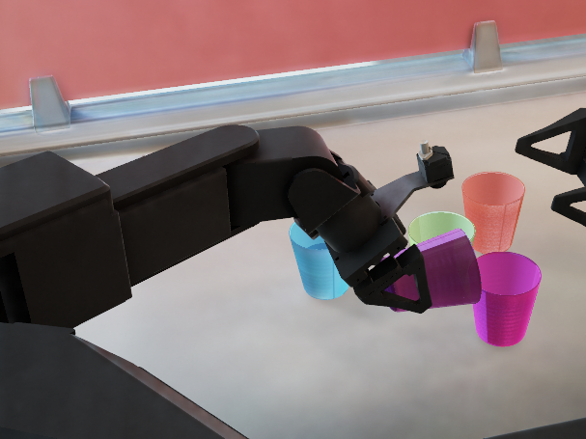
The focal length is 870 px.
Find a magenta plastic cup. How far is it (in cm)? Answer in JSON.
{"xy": [502, 283], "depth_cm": 94.9}
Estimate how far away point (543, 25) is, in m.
1.40
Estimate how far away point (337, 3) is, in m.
1.29
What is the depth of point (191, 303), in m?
1.01
